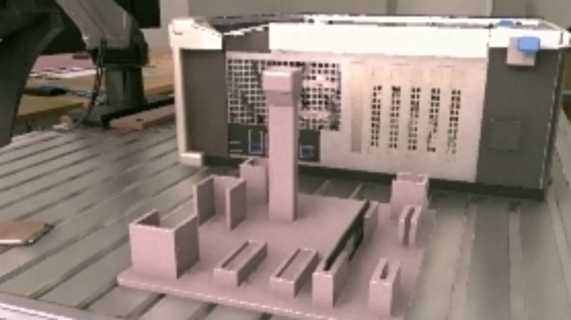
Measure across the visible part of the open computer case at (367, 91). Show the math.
Actual size ≈ 41.8 cm
Edges: (172, 71), (560, 112)
Apparent size = √((560 - 172)² + (112 - 71)²) = 390 px
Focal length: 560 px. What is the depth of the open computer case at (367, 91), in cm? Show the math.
Distance = focal length × actual size / apparent size = 560 × 41.8 / 390 = 60.0 cm
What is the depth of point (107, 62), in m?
0.91
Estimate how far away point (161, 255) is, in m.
0.40
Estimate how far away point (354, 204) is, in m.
0.56
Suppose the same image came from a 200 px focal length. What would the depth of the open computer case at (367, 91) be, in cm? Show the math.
Distance = focal length × actual size / apparent size = 200 × 41.8 / 390 = 21.4 cm
